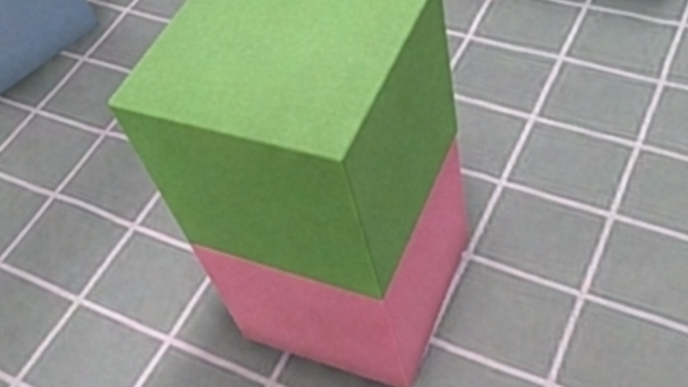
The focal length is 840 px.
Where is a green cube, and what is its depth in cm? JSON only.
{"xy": [283, 52], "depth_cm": 22.9}
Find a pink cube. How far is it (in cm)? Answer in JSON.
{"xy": [389, 330], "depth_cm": 27.2}
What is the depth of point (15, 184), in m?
0.401
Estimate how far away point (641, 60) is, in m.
0.397
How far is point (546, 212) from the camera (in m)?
0.351
